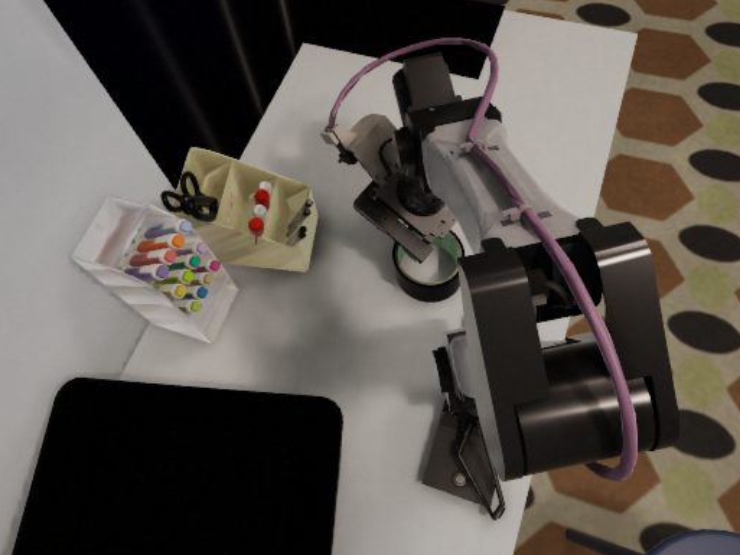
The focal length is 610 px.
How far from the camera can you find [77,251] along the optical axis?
0.59 metres

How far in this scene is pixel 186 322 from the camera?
0.69 meters

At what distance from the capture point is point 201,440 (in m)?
0.70

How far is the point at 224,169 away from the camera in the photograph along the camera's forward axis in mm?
754

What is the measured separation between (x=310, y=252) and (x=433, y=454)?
0.29m

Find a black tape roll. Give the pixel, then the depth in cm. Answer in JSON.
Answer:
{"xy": [407, 287], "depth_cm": 74.3}

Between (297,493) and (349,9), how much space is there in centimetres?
73.8

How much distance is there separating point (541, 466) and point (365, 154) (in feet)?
1.33

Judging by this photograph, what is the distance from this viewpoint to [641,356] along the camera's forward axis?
30.8 centimetres

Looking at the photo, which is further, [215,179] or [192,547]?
[215,179]

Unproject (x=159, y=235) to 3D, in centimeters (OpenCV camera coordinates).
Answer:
(-22.0, -4.4, 62.7)

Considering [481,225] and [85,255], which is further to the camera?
[85,255]

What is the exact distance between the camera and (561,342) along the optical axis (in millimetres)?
387

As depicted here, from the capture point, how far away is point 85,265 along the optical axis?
1.984 ft

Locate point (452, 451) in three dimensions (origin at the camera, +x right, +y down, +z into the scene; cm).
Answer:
(8.8, 18.7, 67.5)

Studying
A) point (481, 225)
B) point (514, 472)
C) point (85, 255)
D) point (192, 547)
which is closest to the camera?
point (514, 472)

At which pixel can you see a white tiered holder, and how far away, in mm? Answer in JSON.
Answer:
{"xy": [208, 323], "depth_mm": 772}

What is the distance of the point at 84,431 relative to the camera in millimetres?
675

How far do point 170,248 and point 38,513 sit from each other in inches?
11.63
